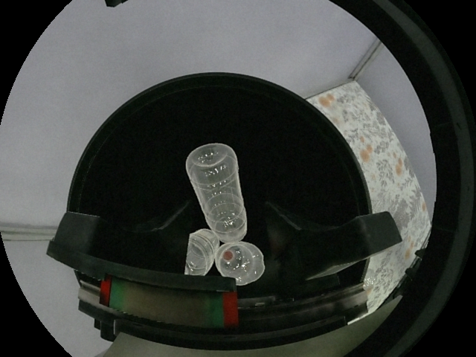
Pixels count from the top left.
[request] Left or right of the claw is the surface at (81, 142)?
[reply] left
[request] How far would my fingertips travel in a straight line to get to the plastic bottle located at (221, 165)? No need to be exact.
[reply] roughly 0.04 meters
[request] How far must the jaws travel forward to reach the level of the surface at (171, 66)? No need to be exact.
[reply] roughly 0.17 meters
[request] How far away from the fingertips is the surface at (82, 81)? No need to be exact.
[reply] roughly 0.23 meters
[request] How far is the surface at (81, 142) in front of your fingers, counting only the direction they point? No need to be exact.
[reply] roughly 0.10 meters
